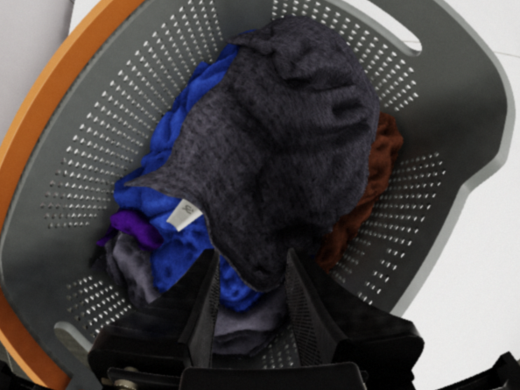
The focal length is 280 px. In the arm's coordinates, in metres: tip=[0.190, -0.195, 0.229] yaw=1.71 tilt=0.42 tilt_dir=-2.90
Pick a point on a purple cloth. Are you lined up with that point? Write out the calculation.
Purple cloth: pixel (139, 228)
Going straight down, the gripper lands at: (256, 236)
Gap right in the image ~ -0.121 m
Gap up in the image ~ 0.005 m
Image right, in the arm's axes = (cos(yaw), sin(yaw)) = (cos(1.71), sin(1.71)) = (-0.139, 0.990)
Image up, in the arm's axes = (-sin(yaw), cos(yaw)) = (-0.990, -0.139)
Move = gap right * image right + gap up * image up = -0.121 * (-0.139, 0.990) + 0.005 * (-0.990, -0.139) = (0.012, -0.120) m
New position = tip + move = (0.190, -0.195) + (0.012, -0.120) = (0.202, -0.315) m
Distance to move = sqrt(0.012**2 + (-0.120)**2) = 0.121 m
Lined up (within 0.02 m)? 0.121 >= 0.02, so no
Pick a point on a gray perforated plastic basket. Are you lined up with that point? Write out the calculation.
Gray perforated plastic basket: pixel (459, 77)
Going straight down, the gripper lands at: (256, 236)
Gap right in the image ~ 0.156 m
Gap up in the image ~ 0.126 m
Image right, in the arm's axes = (cos(yaw), sin(yaw)) = (cos(1.71), sin(1.71)) = (-0.139, 0.990)
Image up, in the arm's axes = (-sin(yaw), cos(yaw)) = (-0.990, -0.139)
Move = gap right * image right + gap up * image up = 0.156 * (-0.139, 0.990) + 0.126 * (-0.990, -0.139) = (-0.146, 0.137) m
New position = tip + move = (0.190, -0.195) + (-0.146, 0.137) = (0.044, -0.058) m
Distance to move = sqrt((-0.146)**2 + 0.137**2) = 0.200 m
Lined up (within 0.02 m)? 0.200 >= 0.02, so no
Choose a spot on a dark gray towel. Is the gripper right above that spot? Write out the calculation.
Dark gray towel: pixel (275, 126)
Going straight down, the gripper lands at: (256, 236)
Gap right in the image ~ 0.017 m
Gap up in the image ~ 0.098 m
Image right, in the arm's axes = (cos(yaw), sin(yaw)) = (cos(1.71), sin(1.71)) = (-0.139, 0.990)
Image up, in the arm's axes = (-sin(yaw), cos(yaw)) = (-0.990, -0.139)
Move = gap right * image right + gap up * image up = 0.017 * (-0.139, 0.990) + 0.098 * (-0.990, -0.139) = (-0.099, 0.003) m
New position = tip + move = (0.190, -0.195) + (-0.099, 0.003) = (0.091, -0.192) m
Distance to move = sqrt((-0.099)**2 + 0.003**2) = 0.099 m
Lined up (within 0.02 m)? 0.099 >= 0.02, so no
